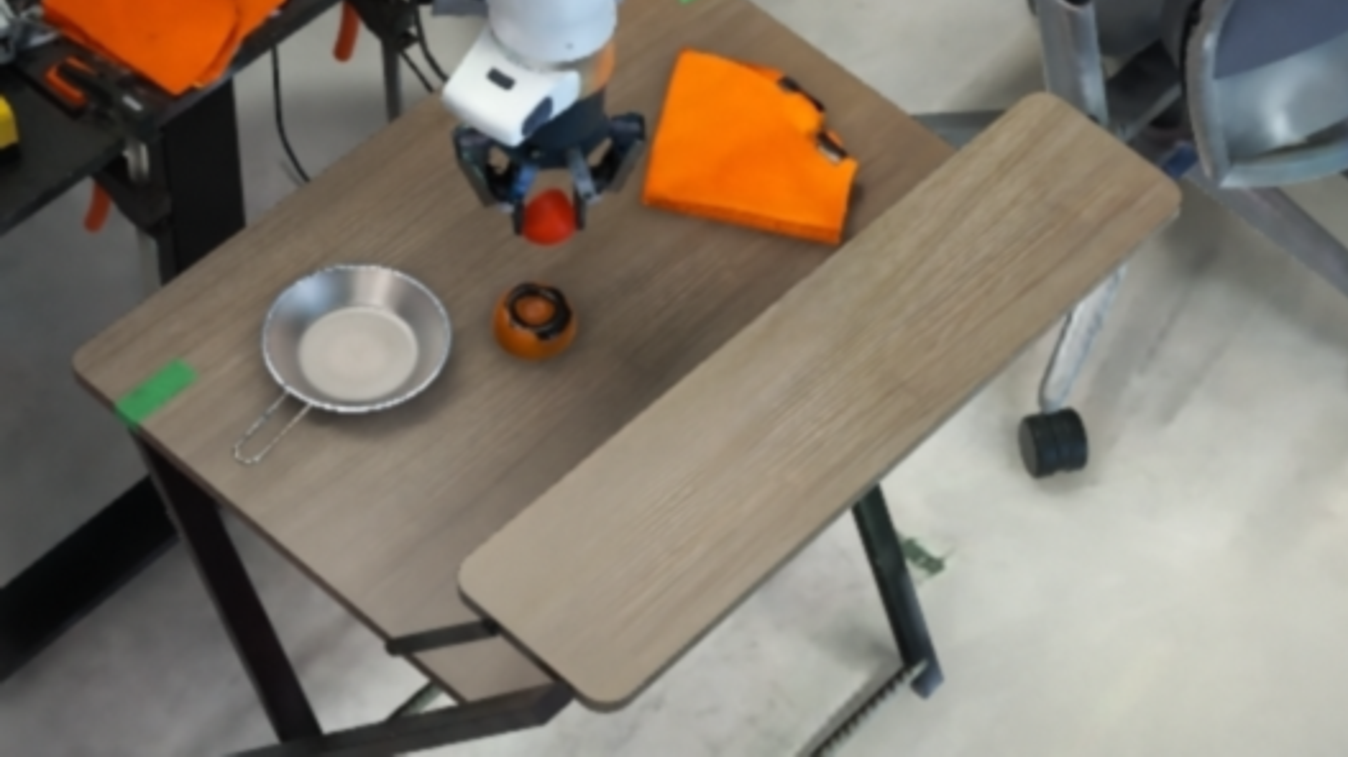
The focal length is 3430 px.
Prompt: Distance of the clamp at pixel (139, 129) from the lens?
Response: 9 feet.

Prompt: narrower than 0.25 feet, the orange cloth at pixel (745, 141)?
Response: No.

